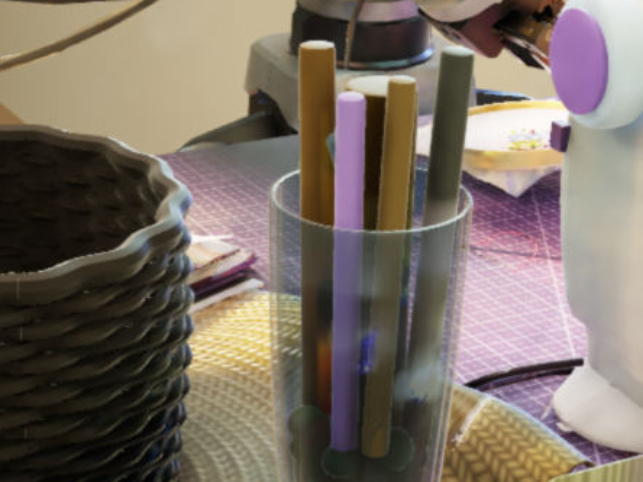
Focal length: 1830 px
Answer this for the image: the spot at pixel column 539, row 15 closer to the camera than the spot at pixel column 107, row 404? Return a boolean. false
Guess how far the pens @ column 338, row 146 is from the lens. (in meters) I'd estimate 0.562 m.
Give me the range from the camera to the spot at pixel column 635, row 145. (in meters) That's 0.659 m.
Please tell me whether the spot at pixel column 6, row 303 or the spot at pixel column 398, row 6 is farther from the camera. The spot at pixel column 398, row 6 is further away.
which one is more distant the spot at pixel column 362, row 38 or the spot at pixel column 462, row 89 The spot at pixel column 362, row 38, it's more distant.
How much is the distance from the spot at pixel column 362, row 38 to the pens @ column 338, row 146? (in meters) Approximately 0.590 m.
